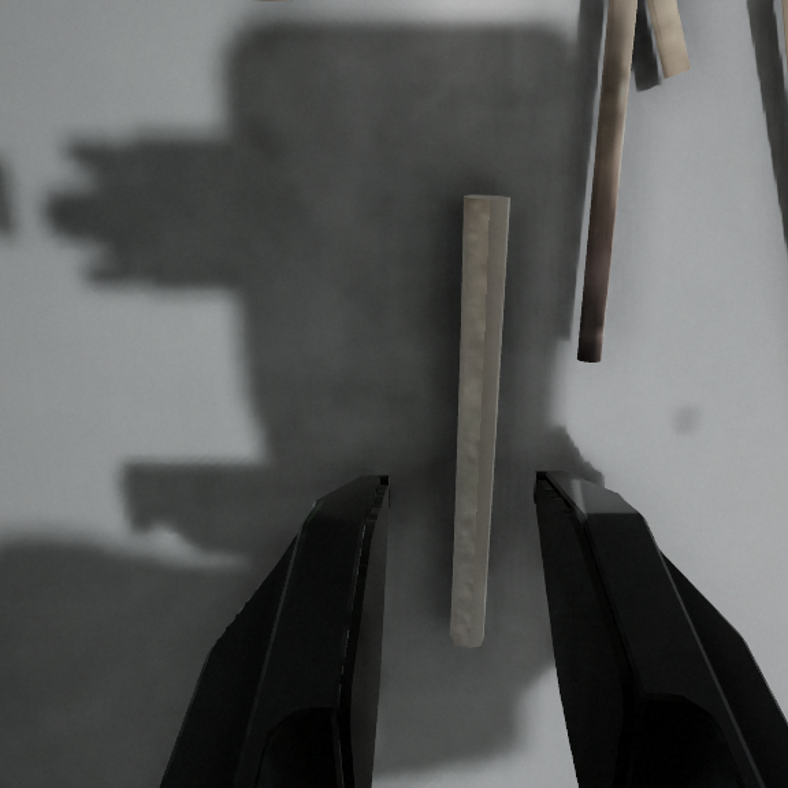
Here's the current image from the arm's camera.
> Sideways, where's the spot at pixel (x=565, y=12) compared to the fingertips?
1.3 cm right.
> Which direction and how far sideways to align the fingertips with the spot at pixel (x=197, y=21)?
3.7 cm left.
> By how much, and which way, is the spot at pixel (x=647, y=475) off to the side of the gripper?
3.2 cm right.
> I'm the arm. In my wrist camera, how far is the spot at pixel (x=565, y=12) above or below where I'm pointing?
6.9 cm up.
> The spot at pixel (x=197, y=21): how far above or below the gripper axis, as the wrist camera sees it?
6.9 cm up.
> Estimate the distance from the camera to the spot at pixel (x=647, y=475).
Approx. 11.7 cm.
